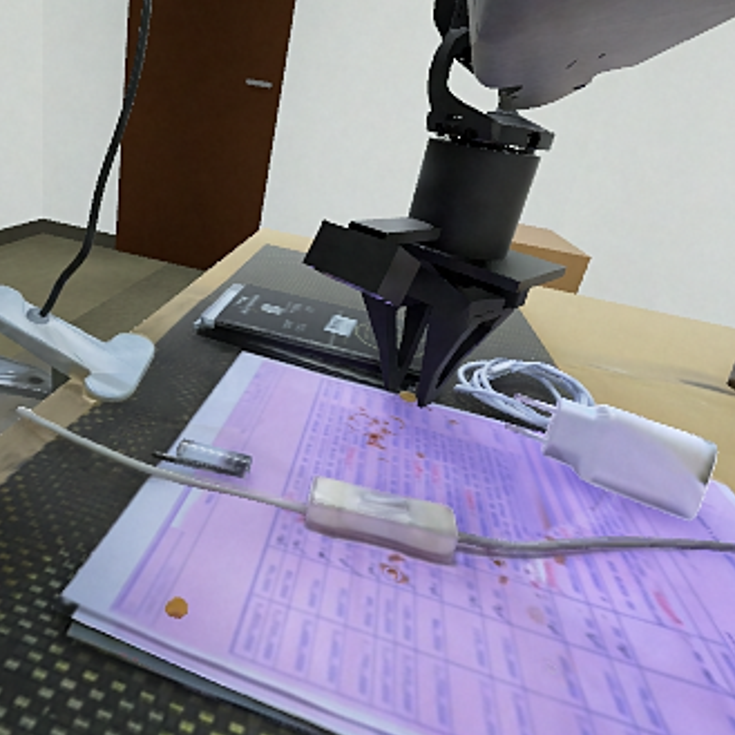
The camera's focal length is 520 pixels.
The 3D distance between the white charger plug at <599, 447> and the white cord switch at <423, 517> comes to 12.7 cm.
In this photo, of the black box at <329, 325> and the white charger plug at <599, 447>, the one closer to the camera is the white charger plug.
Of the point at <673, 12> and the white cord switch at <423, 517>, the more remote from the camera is the white cord switch at <423, 517>.
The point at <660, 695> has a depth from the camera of 21.5 cm.
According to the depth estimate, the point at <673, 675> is 22.5 cm from the camera.
